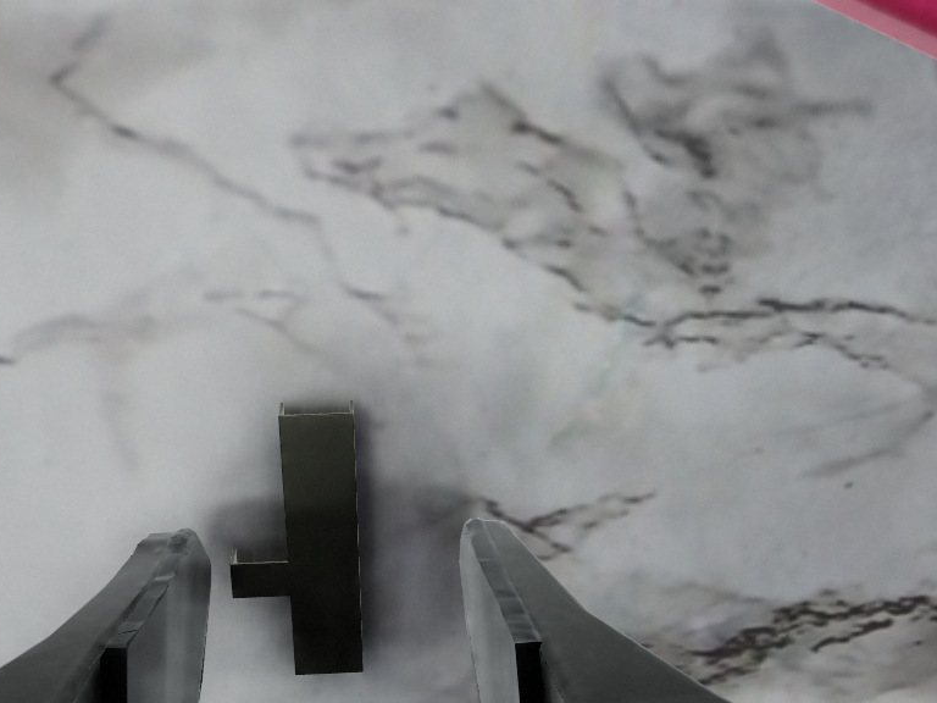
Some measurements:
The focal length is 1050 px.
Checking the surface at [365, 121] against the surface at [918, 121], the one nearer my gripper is the surface at [365, 121].
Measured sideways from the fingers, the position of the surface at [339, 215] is 2 mm right.
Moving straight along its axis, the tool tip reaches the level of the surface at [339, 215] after 31 mm.
